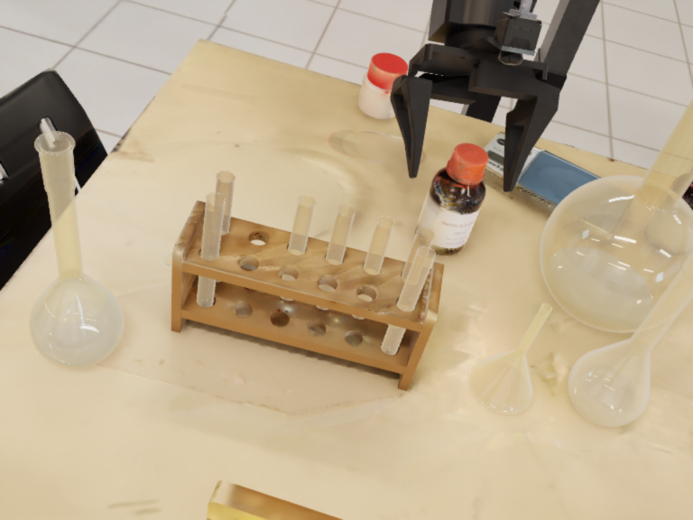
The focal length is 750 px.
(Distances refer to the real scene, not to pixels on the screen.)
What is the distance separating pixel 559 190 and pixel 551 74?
63.8 centimetres

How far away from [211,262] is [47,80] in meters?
0.342

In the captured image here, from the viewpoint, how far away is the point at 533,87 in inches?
23.41

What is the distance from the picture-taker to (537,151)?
2.514 feet

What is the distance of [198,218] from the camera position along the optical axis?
0.511 metres

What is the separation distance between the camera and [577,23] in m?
1.223

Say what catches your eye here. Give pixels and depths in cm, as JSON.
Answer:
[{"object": "clear volumetric flask", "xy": [64, 324], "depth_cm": 47.9}, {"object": "clear funnel", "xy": [511, 393], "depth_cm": 54.4}]

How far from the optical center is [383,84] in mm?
748

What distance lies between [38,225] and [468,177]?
1.441 ft

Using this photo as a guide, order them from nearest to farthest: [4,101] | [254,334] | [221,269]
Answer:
[221,269], [254,334], [4,101]

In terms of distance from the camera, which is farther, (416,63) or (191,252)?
(416,63)

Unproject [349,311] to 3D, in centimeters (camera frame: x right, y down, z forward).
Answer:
(0.2, 3.4, 49.8)

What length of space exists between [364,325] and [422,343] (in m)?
0.057

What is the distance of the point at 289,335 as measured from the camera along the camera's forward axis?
0.530 metres

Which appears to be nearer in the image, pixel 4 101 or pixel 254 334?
pixel 254 334

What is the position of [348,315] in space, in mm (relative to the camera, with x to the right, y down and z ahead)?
(2, 41, 553)

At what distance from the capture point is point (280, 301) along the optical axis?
21.68 inches

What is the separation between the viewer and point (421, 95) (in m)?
0.582
